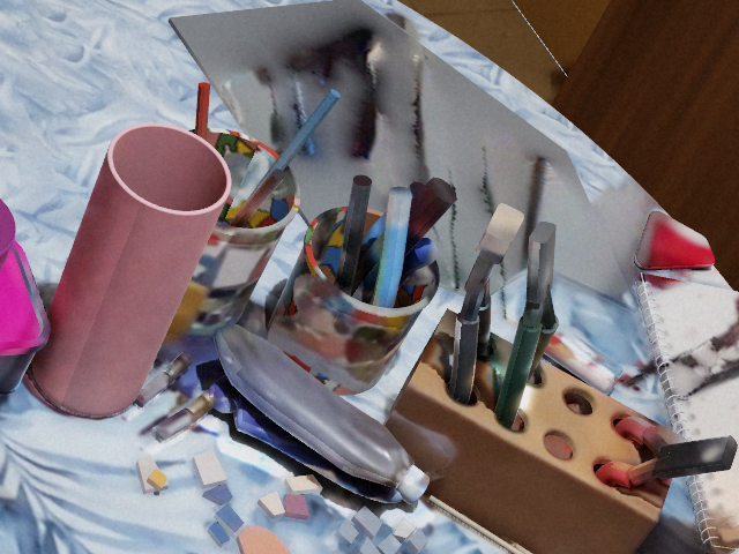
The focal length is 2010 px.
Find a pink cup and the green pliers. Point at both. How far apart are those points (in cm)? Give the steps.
Pink cup: pixel (102, 368), depth ≈ 121.9 cm
Green pliers: pixel (525, 354), depth ≈ 122.4 cm
Gap in the image plane ≈ 25.8 cm
Depth gap = 122.4 - 121.9 = 0.5 cm
Total distance = sqrt(gap in the image plane^2 + depth gap^2) = sqrt(25.8^2 + 0.5^2) = 25.8 cm
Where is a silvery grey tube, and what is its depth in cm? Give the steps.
Pixel: (350, 453)
Opposite edges: (213, 339), (403, 478)
Size in pixels = sqrt((403 - 213)^2 + (478 - 339)^2) = 235 px
Physical size ≈ 15.1 cm
Distance = focal length * physical size / size in pixels = 2010 * 15.1 / 235 = 129.2 cm
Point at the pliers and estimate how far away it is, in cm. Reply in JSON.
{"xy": [476, 326], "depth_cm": 123.9}
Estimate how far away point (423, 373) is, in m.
1.27
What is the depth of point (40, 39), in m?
1.48
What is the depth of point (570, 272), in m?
1.51
